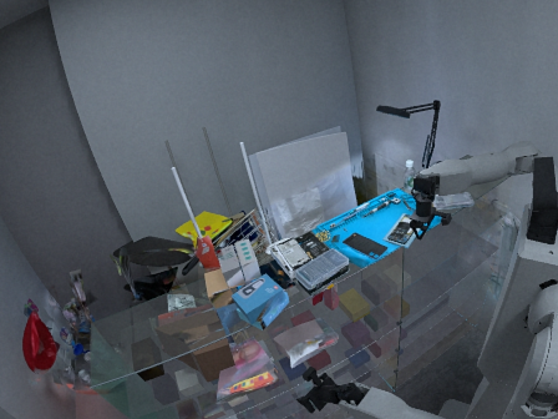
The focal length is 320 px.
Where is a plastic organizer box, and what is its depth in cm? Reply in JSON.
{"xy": [335, 269], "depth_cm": 101.8}
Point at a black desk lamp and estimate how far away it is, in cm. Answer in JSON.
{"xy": [390, 109], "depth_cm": 110.1}
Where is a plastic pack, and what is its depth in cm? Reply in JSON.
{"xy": [308, 342], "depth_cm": 106.5}
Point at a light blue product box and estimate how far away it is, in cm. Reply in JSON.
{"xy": [259, 301], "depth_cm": 88.5}
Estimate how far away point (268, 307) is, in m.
0.90
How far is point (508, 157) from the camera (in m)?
0.99
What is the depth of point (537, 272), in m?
0.48
